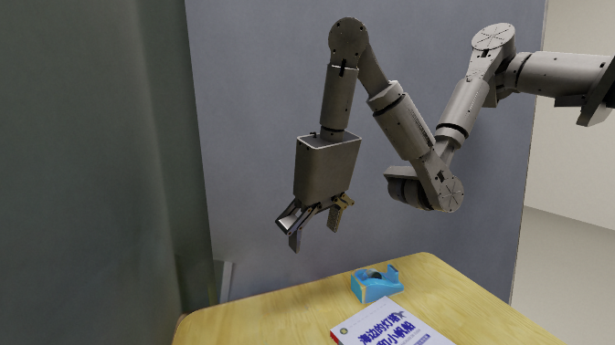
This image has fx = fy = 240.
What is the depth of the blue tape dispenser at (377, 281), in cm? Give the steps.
True span ≈ 10.4 cm
Opposite edges: (351, 289), (398, 275)
Span in pixels = √((398 − 351)² + (289 − 275)²) = 49 px
Depth = focal length × true span / span in pixels = 240 × 10.4 / 49 = 50.9 cm
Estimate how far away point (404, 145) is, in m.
0.348
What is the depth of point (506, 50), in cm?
48.8
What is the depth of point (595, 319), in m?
1.314
